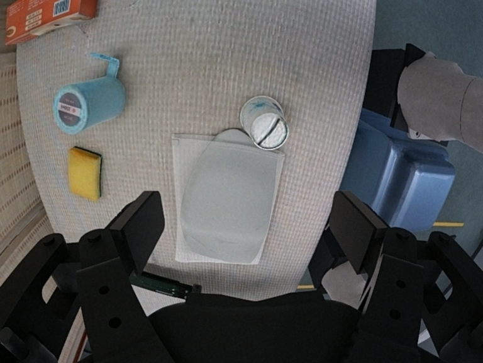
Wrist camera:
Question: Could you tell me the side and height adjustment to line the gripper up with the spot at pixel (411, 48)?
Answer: right: 305 mm, up: 183 mm

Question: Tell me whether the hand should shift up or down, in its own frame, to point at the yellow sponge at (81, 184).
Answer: down

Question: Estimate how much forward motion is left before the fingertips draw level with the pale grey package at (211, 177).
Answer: approx. 223 mm

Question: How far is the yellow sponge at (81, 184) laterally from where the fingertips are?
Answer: left: 320 mm

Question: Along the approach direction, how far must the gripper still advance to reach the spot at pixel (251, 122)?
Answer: approx. 183 mm

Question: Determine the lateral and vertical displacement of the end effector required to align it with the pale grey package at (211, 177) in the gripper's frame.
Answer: left: 50 mm, down: 67 mm

